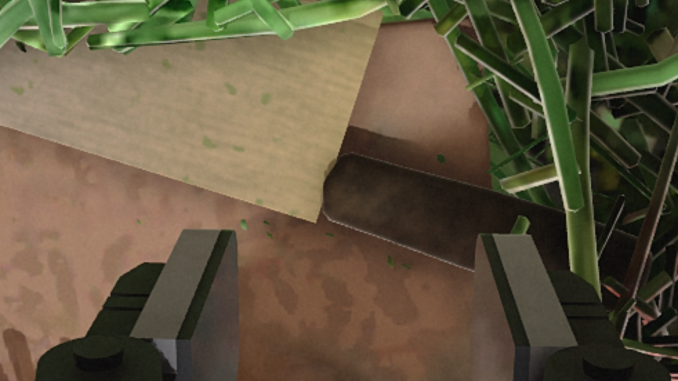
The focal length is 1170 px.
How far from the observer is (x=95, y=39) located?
343 millimetres

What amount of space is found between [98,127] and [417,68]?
105mm

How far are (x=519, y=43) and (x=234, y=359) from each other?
0.724ft

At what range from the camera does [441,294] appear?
1.312ft

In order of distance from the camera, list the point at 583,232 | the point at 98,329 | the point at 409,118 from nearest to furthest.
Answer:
the point at 98,329 → the point at 583,232 → the point at 409,118

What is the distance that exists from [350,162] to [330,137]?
0.033 ft

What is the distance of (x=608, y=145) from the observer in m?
0.387

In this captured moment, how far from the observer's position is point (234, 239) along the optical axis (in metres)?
0.155

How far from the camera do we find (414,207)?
370mm

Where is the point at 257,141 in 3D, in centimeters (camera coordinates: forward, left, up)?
(37.5, 2.6, 1.6)

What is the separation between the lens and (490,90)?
38.2 centimetres

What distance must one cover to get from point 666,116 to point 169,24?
6.50 inches

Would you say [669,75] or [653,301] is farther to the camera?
[653,301]

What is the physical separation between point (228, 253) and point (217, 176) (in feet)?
0.760

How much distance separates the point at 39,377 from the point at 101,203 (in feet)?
0.957

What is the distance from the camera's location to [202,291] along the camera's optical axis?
13.4 centimetres

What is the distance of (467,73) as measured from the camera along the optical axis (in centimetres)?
37.3

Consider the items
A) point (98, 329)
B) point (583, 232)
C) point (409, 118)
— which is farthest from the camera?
point (409, 118)

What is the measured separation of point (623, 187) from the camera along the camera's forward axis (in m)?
0.407

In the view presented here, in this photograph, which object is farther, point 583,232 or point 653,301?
point 653,301

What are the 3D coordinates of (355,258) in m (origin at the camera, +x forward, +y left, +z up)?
(0.398, -0.006, -0.023)

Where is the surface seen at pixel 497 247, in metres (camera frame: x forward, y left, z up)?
(0.148, -0.020, -0.007)
